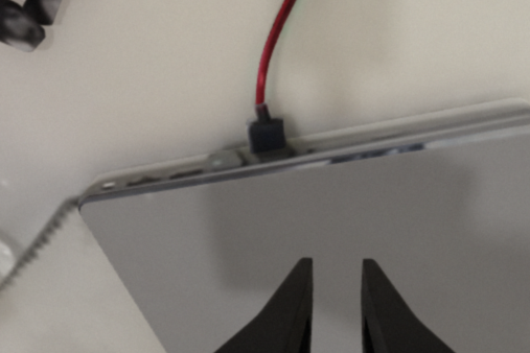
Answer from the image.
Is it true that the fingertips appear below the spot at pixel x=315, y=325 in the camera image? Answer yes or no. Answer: No.
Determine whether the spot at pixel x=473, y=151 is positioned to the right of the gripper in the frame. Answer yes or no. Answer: Yes.
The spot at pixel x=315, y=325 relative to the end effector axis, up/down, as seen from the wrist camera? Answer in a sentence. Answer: The gripper's vertical error to the spot at pixel x=315, y=325, expressed in its own frame, is 9.4 cm down.
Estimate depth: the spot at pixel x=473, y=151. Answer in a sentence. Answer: Measured from the camera, the spot at pixel x=473, y=151 is 16.4 cm away.
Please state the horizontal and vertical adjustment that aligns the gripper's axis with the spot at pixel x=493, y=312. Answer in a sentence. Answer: Aiming the tool tip at the spot at pixel x=493, y=312 without moving forward requires 7.8 cm to the right and 8.2 cm down.
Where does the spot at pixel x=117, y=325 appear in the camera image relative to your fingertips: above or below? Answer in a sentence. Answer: In the camera image, the spot at pixel x=117, y=325 is below the fingertips.
